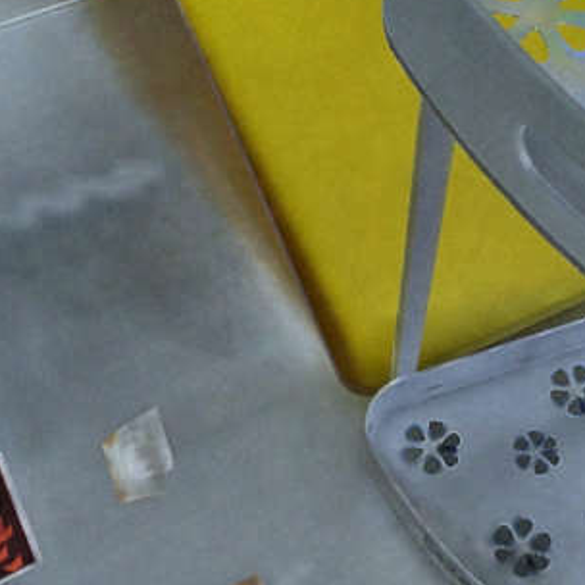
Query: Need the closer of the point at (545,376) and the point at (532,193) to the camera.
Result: the point at (532,193)
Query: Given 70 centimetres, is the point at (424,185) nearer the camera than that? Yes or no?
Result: yes
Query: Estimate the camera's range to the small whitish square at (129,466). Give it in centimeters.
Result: approximately 47.0 centimetres
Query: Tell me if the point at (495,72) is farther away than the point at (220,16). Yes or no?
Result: no
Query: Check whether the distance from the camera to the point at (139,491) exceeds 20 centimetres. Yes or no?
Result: yes
